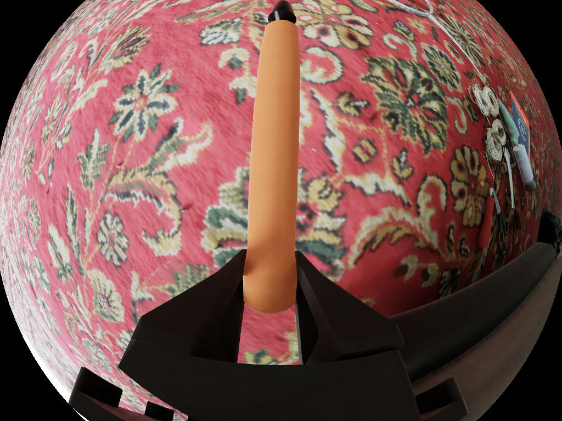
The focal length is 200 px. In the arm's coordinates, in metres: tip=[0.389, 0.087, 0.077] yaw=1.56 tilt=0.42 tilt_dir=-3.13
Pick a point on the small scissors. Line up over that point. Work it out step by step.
Small scissors: pixel (501, 222)
Where the gripper would land: (272, 236)
Gap right in the image ≈ 0.389 m
Gap up in the image ≈ 0.017 m
Image right, in the arm's axes = (cos(yaw), sin(yaw)) = (cos(1.56), sin(1.56)) = (0.011, 1.000)
Image up, in the arm's axes = (-sin(yaw), cos(yaw)) = (-1.000, 0.011)
Move = gap right * image right + gap up * image up = 0.389 * (0.011, 1.000) + 0.017 * (-1.000, 0.011) = (-0.013, 0.389) m
Goal = tip + move = (0.389, 0.087) + (-0.013, 0.389) = (0.376, 0.476) m
Distance to move = sqrt((-0.013)^2 + 0.389^2) = 0.389 m
Already lined up (within 0.02 m)? 0.389 >= 0.02, so no
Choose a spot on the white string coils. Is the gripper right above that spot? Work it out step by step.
White string coils: pixel (492, 152)
Where the gripper would land: (272, 236)
Gap right in the image ≈ 0.347 m
Gap up in the image ≈ 0.132 m
Image right, in the arm's axes = (cos(yaw), sin(yaw)) = (cos(1.56), sin(1.56)) = (0.011, 1.000)
Image up, in the arm's axes = (-sin(yaw), cos(yaw)) = (-1.000, 0.011)
Move = gap right * image right + gap up * image up = 0.347 * (0.011, 1.000) + 0.132 * (-1.000, 0.011) = (-0.128, 0.348) m
Goal = tip + move = (0.389, 0.087) + (-0.128, 0.348) = (0.261, 0.435) m
Distance to move = sqrt((-0.128)^2 + 0.348^2) = 0.371 m
Lined up (within 0.02 m)? 0.371 >= 0.02, so no
